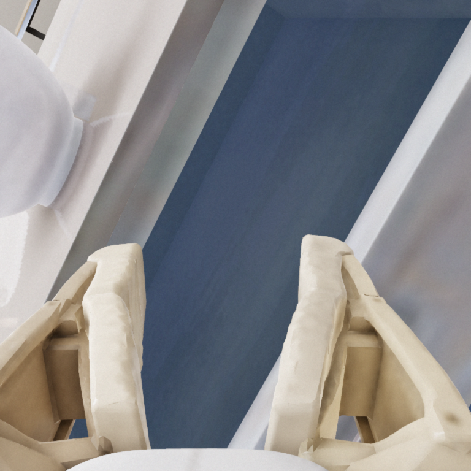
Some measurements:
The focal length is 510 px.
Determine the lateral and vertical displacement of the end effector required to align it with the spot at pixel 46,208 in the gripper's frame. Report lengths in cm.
11.7 cm to the left, 4.7 cm down
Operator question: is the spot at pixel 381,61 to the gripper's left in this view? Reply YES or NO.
NO
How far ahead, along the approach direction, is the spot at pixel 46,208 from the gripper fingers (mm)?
161 mm
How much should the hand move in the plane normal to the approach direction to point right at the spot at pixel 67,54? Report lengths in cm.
16.1 cm to the left, 2.1 cm up
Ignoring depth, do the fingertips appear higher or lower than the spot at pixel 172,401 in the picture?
higher
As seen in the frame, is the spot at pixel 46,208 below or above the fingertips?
above
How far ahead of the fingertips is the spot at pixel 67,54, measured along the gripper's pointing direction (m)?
0.389 m
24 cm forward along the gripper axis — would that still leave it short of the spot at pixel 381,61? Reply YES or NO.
YES
